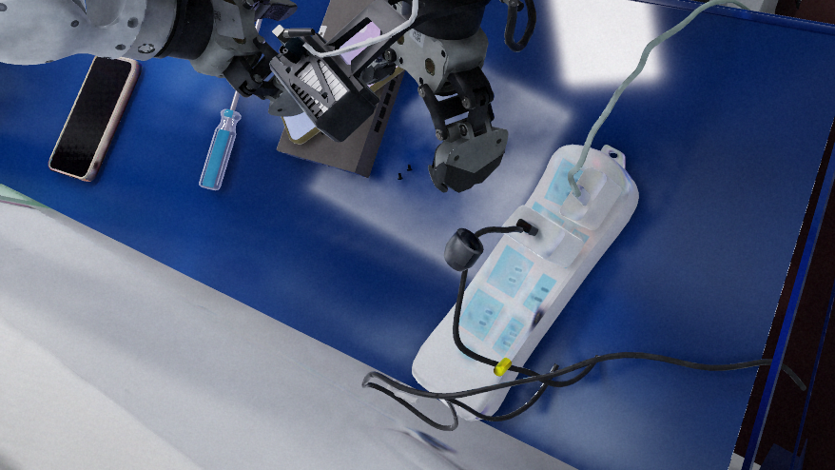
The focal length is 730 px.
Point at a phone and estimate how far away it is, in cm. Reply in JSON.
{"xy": [102, 80], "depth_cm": 91.2}
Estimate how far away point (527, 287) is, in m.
0.589
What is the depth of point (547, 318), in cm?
58.3
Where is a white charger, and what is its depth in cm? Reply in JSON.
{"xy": [532, 237], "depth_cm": 54.2}
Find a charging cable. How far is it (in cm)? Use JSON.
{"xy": [580, 165], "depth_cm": 50.3}
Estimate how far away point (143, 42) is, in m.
0.552
